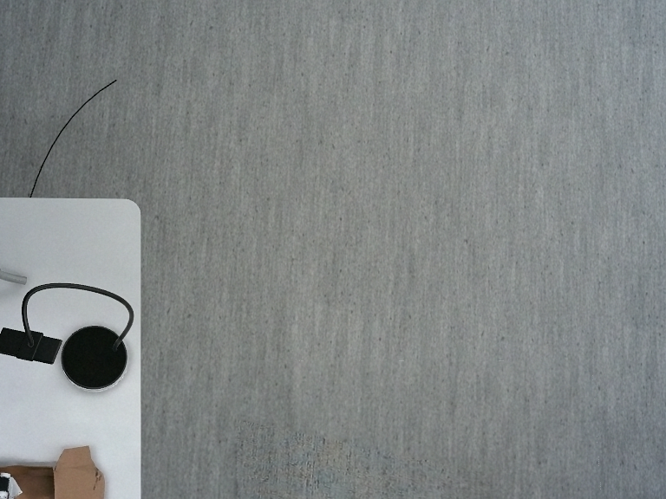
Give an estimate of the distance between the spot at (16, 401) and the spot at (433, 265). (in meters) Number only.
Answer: 1.58
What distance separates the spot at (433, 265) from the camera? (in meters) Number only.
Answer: 5.57
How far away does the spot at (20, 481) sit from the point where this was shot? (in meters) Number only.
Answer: 4.48
